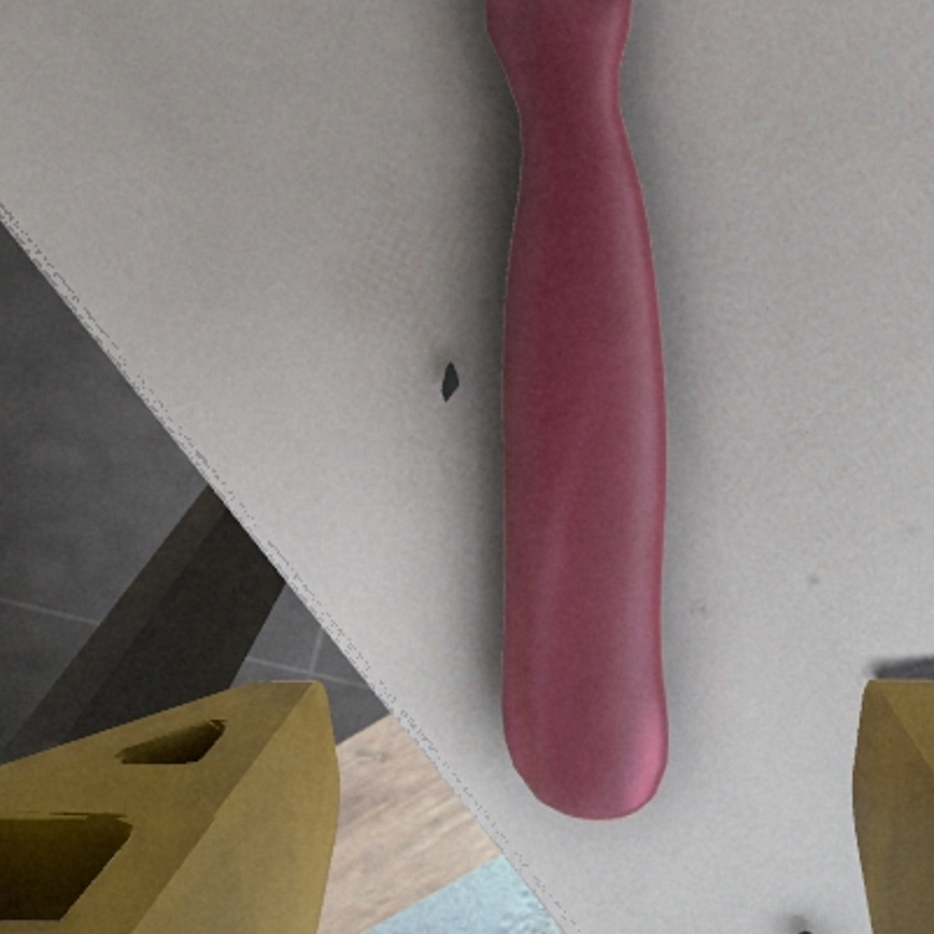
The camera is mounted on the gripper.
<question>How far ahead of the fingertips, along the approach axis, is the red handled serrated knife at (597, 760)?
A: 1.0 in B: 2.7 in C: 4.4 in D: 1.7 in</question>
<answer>D: 1.7 in</answer>
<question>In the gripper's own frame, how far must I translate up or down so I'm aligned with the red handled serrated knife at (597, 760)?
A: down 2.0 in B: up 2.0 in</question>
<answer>A: down 2.0 in</answer>
